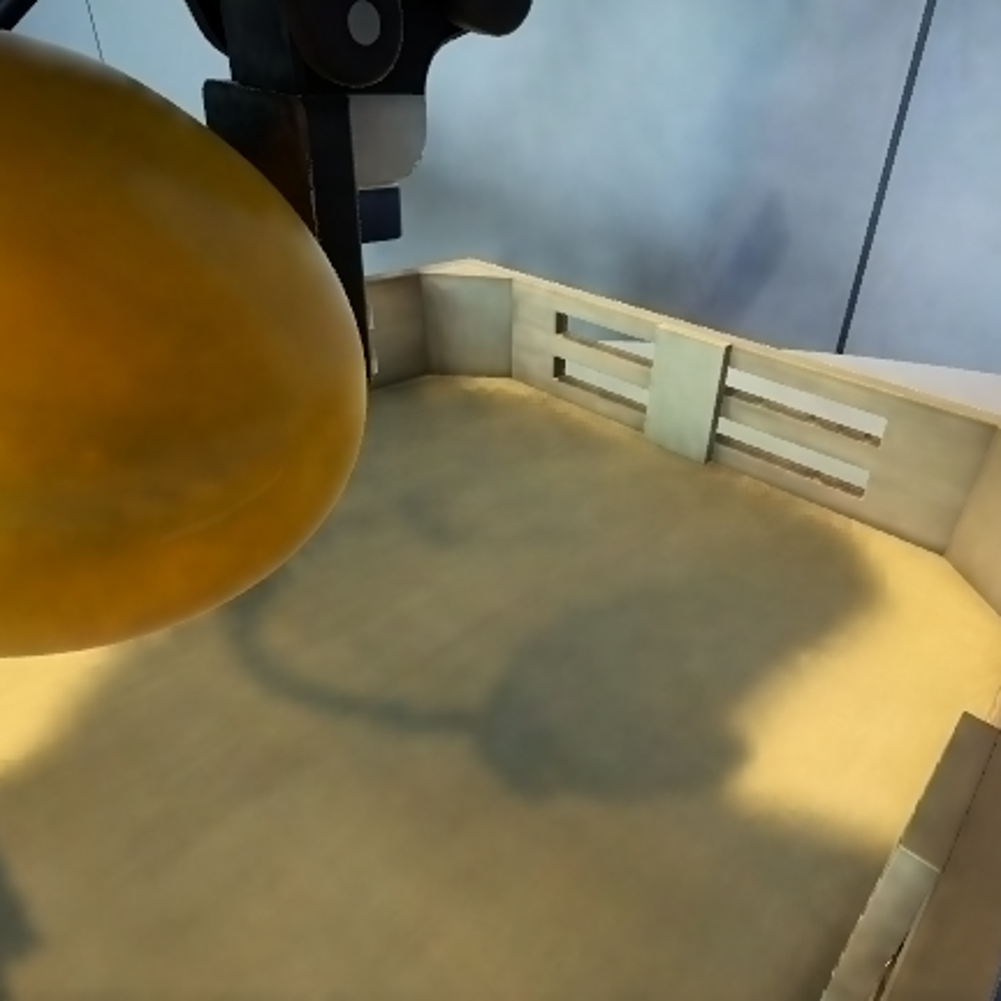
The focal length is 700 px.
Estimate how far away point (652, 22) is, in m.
1.050
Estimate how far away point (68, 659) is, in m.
0.168
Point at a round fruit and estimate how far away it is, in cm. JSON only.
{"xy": [33, 239], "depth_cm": 5.0}
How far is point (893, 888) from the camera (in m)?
0.092
